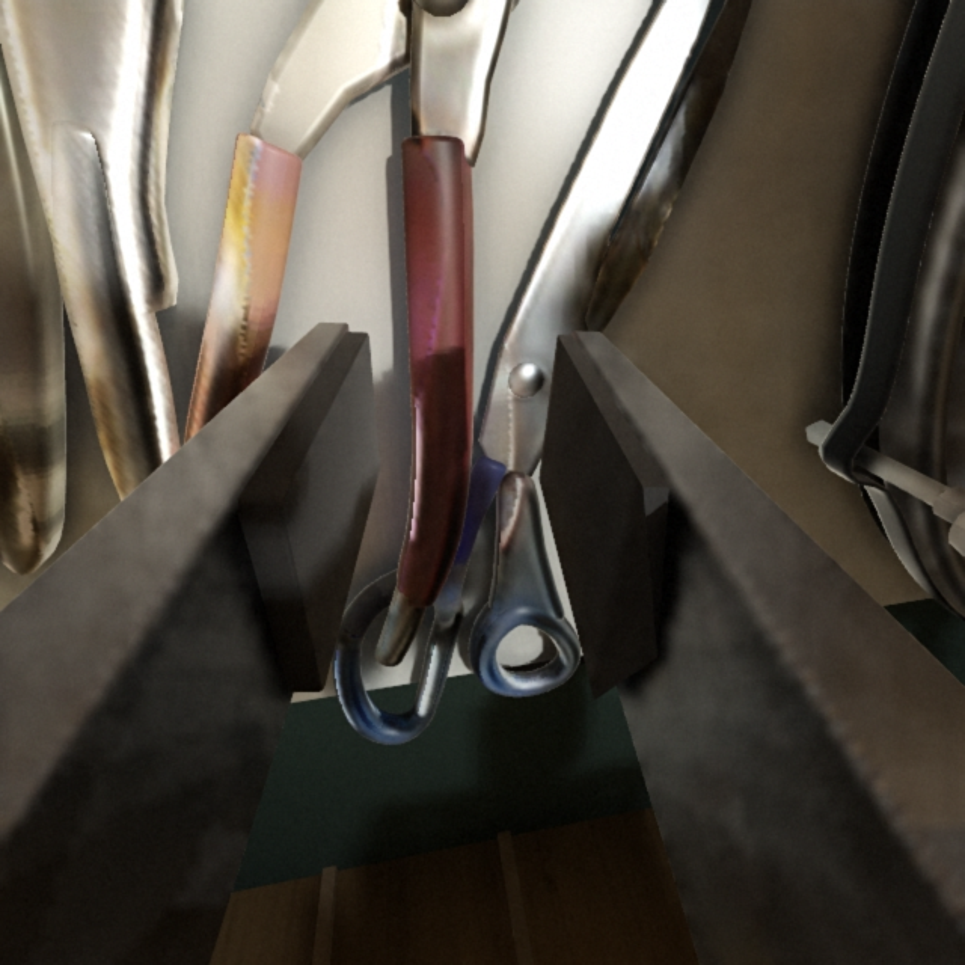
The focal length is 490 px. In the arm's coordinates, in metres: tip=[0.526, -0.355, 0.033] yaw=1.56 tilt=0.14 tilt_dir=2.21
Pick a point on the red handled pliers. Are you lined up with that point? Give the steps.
Red handled pliers: pixel (441, 169)
Where the gripper would land: (441, 350)
Offset right in the picture: about 0.000 m
Offset up in the picture: about 0.033 m
Picture right, in the arm's axes = (cos(yaw), sin(yaw)) = (cos(1.56), sin(1.56)) = (0.011, 1.000)
Picture up, in the arm's axes = (-sin(yaw), cos(yaw)) = (-1.000, 0.011)
Move = offset right * picture right + offset up * picture up = 0.000 * (0.011, 1.000) + 0.033 * (-1.000, 0.011) = (-0.033, 0.000) m
Goal = tip + move = (0.526, -0.355) + (-0.033, 0.000) = (0.493, -0.355) m
Length of the move = sqrt((-0.033)^2 + 0.000^2) = 0.033 m
Lined up (within 0.02 m)? 0.033 >= 0.02, so no
